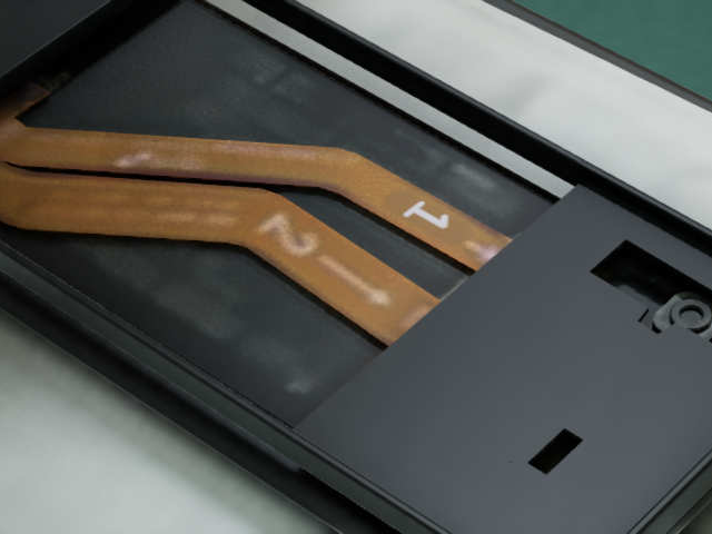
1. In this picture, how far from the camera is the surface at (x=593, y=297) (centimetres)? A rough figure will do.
45
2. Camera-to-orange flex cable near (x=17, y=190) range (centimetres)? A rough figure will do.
48
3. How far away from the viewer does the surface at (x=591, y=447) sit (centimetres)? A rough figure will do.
43
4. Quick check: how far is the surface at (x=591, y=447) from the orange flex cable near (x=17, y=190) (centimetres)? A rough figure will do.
12
